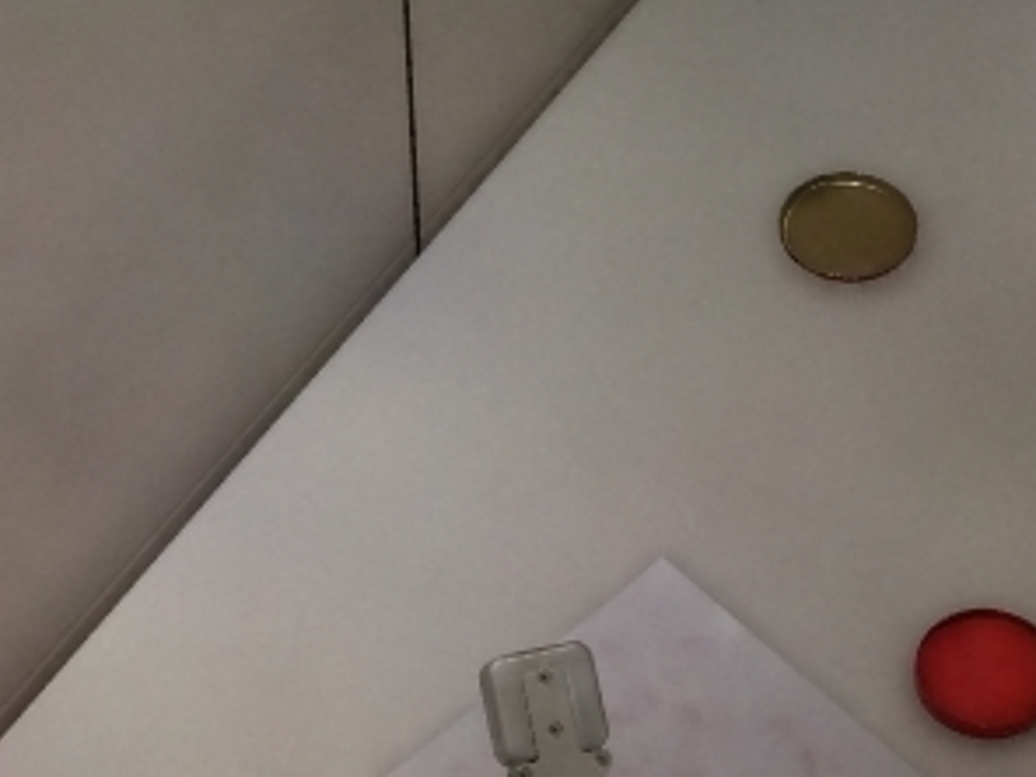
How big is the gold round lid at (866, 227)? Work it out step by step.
Real span ~ 6.6 cm
Opposite edges: (777, 227), (916, 227)
Span in pixels = 916 - 777 = 139 px
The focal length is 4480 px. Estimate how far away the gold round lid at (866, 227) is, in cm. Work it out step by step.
Depth = focal length * real span / span in pixels = 4480 * 6.6 / 139 = 212.7 cm
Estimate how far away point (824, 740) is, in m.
1.93
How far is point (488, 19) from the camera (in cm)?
210.4
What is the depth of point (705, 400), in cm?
206.4
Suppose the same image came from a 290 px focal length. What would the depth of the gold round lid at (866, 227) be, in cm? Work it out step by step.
Depth = focal length * real span / span in pixels = 290 * 6.6 / 139 = 13.8 cm
